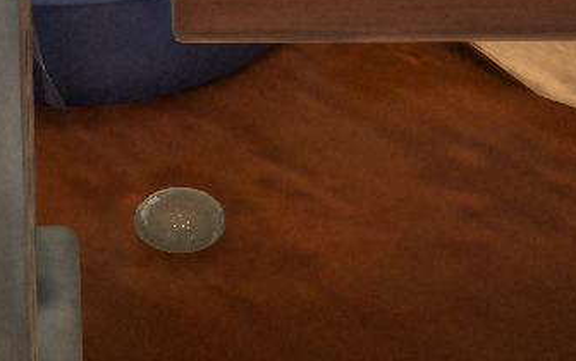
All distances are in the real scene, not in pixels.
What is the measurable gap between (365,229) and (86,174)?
0.060m

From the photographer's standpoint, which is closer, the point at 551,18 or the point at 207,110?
the point at 551,18

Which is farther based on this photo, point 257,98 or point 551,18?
point 257,98

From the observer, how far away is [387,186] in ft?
1.615

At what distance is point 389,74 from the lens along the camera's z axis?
1.753 feet

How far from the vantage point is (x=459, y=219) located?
48.2 cm

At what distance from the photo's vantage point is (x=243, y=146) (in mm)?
504

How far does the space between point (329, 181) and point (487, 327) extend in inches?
2.37

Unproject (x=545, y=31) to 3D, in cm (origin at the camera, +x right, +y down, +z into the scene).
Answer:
(2.8, -1.6, 25.9)

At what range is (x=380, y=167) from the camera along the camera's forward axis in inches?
19.64

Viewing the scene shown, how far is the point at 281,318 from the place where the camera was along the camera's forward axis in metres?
0.449

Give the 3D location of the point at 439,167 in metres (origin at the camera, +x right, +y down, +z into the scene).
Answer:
(0.032, -0.003, 0.500)

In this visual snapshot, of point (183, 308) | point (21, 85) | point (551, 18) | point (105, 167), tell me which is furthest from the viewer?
point (105, 167)

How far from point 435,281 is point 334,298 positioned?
0.070 feet

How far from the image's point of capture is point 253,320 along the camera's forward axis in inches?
17.66

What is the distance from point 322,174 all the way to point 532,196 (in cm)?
4.4

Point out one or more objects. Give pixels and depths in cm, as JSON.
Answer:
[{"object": "glass pebble", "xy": [205, 224], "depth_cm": 46.4}]

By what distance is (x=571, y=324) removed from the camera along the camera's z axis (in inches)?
17.75
